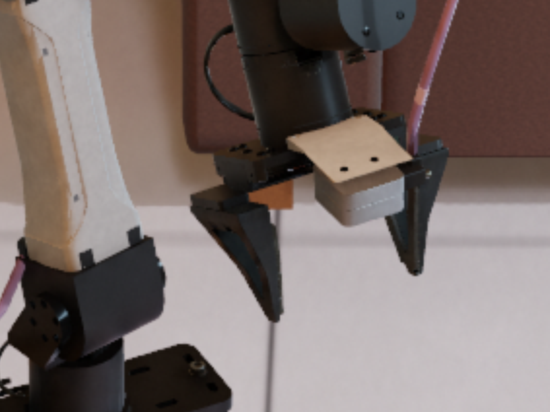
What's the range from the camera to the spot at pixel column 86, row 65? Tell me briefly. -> 3.43 m, roughly.
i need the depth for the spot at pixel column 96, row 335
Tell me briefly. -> I'd say 3.47 m.
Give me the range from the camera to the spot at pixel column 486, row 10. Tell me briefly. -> Approximately 4.81 m.
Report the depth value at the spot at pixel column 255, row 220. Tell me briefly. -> Somewhere near 3.18 m.
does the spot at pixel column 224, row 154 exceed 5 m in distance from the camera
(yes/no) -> No.
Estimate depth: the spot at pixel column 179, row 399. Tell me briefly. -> About 3.59 m.
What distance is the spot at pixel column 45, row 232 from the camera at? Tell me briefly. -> Its depth is about 3.47 m.
